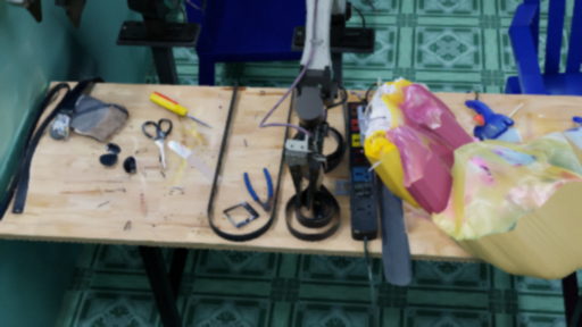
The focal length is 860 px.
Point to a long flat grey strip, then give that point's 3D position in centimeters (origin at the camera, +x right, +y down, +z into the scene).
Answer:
(400, 252), at (22.4, 18.2, 175.8)

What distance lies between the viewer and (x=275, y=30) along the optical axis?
2715 mm

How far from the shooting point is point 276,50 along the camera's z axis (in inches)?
104.43

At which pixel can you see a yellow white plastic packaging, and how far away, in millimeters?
(382,112), 1868 millimeters

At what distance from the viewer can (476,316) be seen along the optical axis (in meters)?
2.277

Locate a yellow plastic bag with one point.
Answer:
(539,234)

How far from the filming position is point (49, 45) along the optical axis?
2.177 meters

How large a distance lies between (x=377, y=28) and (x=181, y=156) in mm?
1327

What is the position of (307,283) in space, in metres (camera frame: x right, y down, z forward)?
(0.045, 0.330, 2.374)

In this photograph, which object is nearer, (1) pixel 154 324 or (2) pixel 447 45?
(1) pixel 154 324

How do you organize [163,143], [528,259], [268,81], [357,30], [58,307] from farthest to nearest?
1. [268,81]
2. [58,307]
3. [357,30]
4. [163,143]
5. [528,259]

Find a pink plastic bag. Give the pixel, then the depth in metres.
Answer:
[434,140], 1.862 metres

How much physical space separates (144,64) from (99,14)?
471mm

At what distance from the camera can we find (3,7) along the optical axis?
6.308 ft

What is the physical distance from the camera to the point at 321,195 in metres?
1.839

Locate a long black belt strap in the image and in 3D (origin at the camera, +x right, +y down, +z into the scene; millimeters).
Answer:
[28,151], at (-605, -28, 1990)

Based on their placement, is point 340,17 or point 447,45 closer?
point 340,17

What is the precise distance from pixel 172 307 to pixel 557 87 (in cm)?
121.5

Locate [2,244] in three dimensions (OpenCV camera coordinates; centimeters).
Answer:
(-66.8, 18.8, 199.8)

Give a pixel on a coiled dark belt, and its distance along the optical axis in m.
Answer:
[325,194], 1.843 m

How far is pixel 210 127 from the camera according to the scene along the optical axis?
202.0 centimetres

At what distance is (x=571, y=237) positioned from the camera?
1.702 meters

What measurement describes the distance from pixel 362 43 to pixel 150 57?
1090mm
